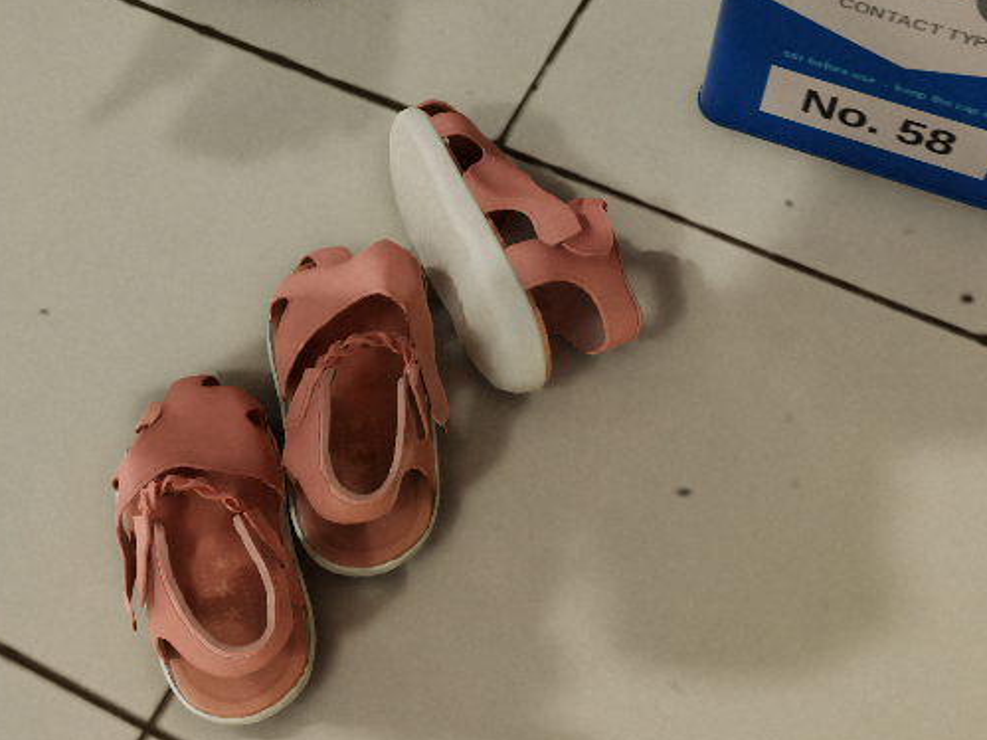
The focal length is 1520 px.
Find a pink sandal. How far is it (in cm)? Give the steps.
Pixel: (380, 454)
Edges: (282, 418), (446, 399)
Apparent size = sqrt((446 - 282)**2 + (418 - 399)**2) = 165 px
Actual size ~ 6.5 cm
Distance = focal length * actual size / apparent size = 1520 * 6.5 / 165 = 59.9 cm
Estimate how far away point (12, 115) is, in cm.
73.2
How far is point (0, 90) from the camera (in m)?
0.74
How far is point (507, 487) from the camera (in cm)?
62.4
